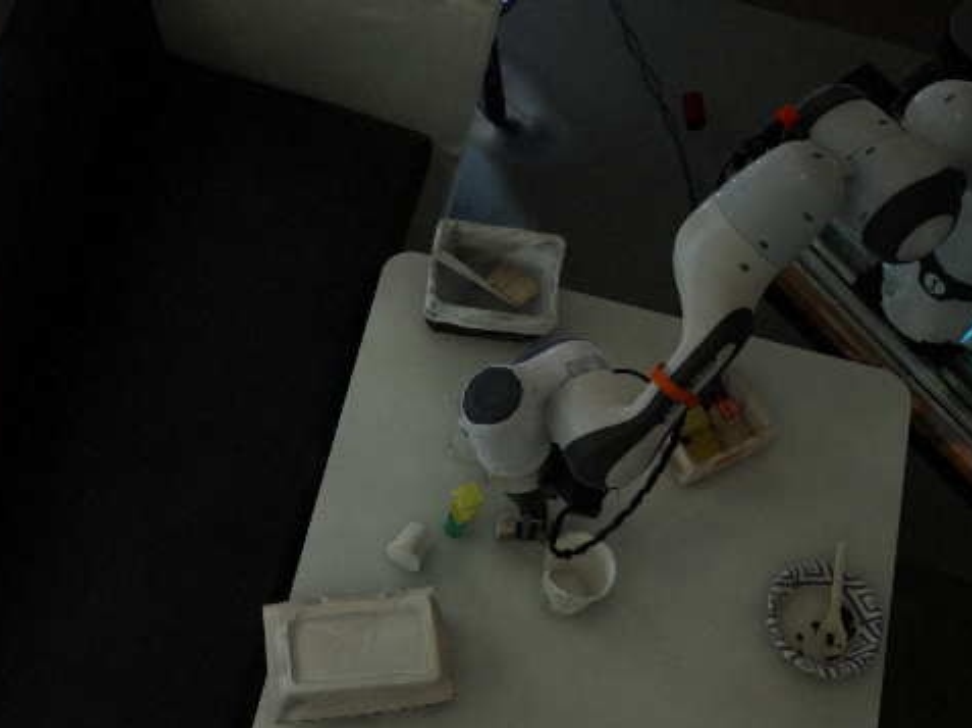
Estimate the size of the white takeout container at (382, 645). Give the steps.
True span ≈ 22.3 cm
Edge pixels: (266, 664), (447, 641)
Span in pixels = sqrt((447 - 266)^2 + (664 - 641)^2) = 182 px
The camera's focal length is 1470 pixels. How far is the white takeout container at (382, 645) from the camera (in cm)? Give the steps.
Depth = focal length * true span / span in pixels = 1470 * 22.3 / 182 = 180.1 cm
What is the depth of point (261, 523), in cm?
218.4
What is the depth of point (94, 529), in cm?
215.9
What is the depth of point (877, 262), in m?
2.105
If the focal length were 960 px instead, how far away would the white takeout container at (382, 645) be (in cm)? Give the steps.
Depth = focal length * true span / span in pixels = 960 * 22.3 / 182 = 117.6 cm
